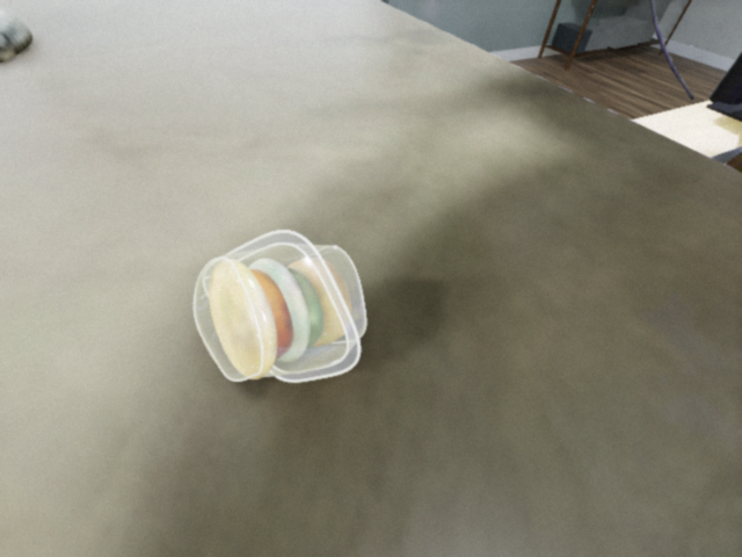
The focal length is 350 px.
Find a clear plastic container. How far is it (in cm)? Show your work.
Position in the image: (314, 310)
Endpoints: (193, 306), (365, 306)
Size in pixels = 365 - 193 = 172 px
Physical size ≈ 3.9 cm
Distance = focal length × physical size / size in pixels = 350 × 3.9 / 172 = 7.9 cm
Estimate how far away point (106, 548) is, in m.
0.070
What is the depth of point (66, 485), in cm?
7.7
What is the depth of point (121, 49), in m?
0.263
